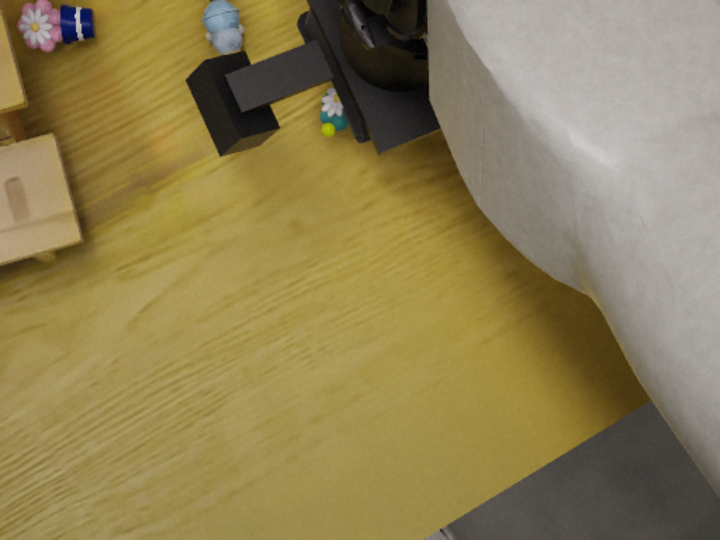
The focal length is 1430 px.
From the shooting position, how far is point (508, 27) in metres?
0.499

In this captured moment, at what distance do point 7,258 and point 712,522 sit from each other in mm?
986

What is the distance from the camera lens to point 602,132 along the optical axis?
47.4 cm

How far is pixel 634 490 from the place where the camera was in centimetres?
153.0

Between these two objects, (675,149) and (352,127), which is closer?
(675,149)

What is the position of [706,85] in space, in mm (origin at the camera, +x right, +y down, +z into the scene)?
(117, -62, 482)

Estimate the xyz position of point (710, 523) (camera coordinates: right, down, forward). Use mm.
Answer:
(374, 270, 1526)

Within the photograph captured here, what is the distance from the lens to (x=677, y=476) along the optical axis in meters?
1.532

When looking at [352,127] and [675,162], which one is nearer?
[675,162]

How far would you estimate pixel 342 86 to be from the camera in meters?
0.724

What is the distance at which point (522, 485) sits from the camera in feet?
5.023

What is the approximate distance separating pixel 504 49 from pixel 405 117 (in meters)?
0.213

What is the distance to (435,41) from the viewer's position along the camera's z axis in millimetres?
552

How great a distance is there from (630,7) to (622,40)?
0.016m

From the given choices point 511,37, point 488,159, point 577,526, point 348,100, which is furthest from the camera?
point 577,526

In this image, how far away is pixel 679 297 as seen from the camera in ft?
1.465

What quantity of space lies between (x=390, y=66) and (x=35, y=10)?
245mm
